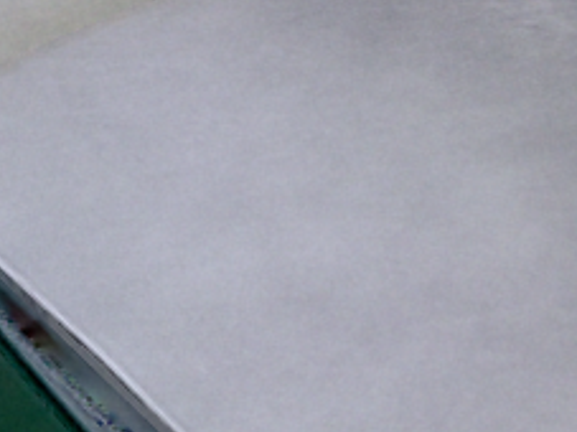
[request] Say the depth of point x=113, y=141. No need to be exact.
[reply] 1.06 metres
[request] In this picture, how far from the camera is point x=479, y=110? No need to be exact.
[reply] 1.05 metres
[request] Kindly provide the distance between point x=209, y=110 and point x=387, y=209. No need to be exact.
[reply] 0.06 metres
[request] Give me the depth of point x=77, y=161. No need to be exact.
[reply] 1.06 metres
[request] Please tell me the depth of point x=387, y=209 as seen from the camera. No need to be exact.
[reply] 1.03 metres
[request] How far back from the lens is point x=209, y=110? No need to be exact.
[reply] 1.07 metres
